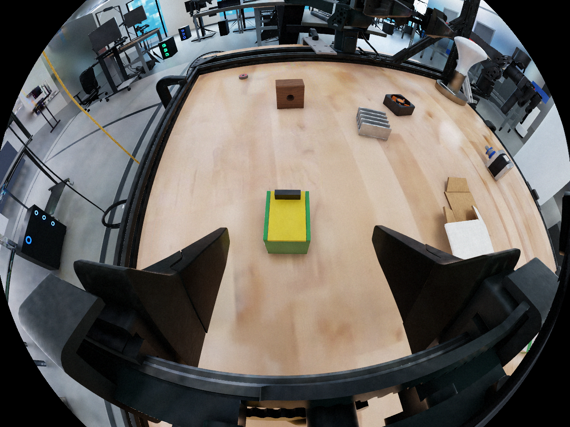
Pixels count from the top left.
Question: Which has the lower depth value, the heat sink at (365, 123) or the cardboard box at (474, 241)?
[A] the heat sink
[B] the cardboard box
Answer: [B] the cardboard box

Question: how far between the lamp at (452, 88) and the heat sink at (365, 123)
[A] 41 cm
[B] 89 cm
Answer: [A] 41 cm

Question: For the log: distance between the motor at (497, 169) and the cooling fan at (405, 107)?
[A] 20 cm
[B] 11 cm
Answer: [A] 20 cm

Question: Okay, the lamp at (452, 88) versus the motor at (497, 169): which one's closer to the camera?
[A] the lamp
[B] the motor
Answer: [B] the motor

